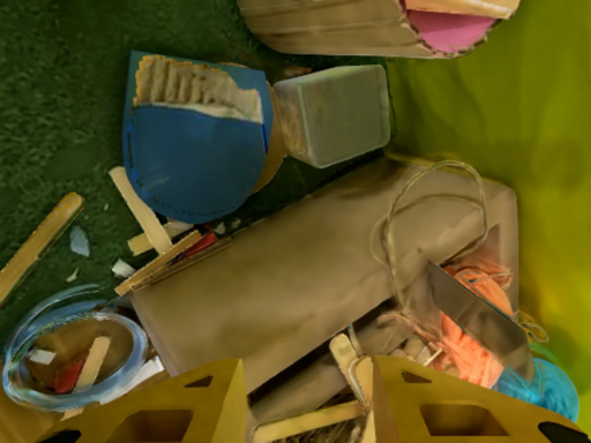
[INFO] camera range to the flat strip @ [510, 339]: 226 millimetres
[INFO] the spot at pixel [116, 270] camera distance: 226 millimetres
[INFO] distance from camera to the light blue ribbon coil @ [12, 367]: 211 millimetres
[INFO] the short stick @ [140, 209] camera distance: 222 millimetres
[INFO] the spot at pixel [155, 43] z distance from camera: 207 millimetres
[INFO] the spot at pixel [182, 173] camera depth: 226 millimetres
